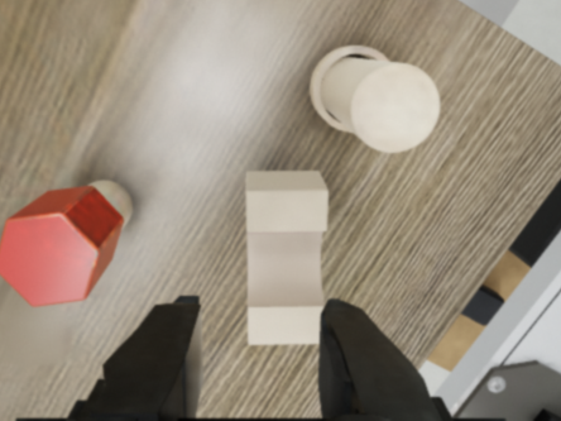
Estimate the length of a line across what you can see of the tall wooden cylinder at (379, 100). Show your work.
Physical size ~ 2.9 cm
Edges: (374, 149), (384, 60)
Apparent size = sqrt((384 - 374)**2 + (149 - 60)**2) = 90 px
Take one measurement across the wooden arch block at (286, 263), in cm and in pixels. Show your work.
Physical size ~ 6.6 cm
Edges: (286, 170), (286, 343)
Apparent size = 343 - 170 = 173 px
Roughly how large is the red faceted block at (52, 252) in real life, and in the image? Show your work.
Physical size ~ 5.2 cm
Edges: (15, 290), (106, 199)
Apparent size = sqrt((106 - 15)**2 + (290 - 199)**2) = 129 px
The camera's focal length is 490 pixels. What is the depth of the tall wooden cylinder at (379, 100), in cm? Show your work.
Depth = focal length * physical size / apparent size = 490 * 2.9 / 90 = 15.8 cm
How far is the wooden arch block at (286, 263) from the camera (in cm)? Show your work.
Depth = focal length * physical size / apparent size = 490 * 6.6 / 173 = 18.7 cm
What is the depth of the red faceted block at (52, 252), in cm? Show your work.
Depth = focal length * physical size / apparent size = 490 * 5.2 / 129 = 19.8 cm
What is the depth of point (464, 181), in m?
0.260
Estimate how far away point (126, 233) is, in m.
0.266
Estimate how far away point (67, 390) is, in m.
0.292
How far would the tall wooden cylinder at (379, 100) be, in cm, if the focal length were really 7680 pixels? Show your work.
Depth = focal length * physical size / apparent size = 7680 * 2.9 / 90 = 247.5 cm
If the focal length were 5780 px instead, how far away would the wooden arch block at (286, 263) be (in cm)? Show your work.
Depth = focal length * physical size / apparent size = 5780 * 6.6 / 173 = 220.5 cm
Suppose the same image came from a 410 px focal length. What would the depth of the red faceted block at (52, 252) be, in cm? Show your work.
Depth = focal length * physical size / apparent size = 410 * 5.2 / 129 = 16.5 cm
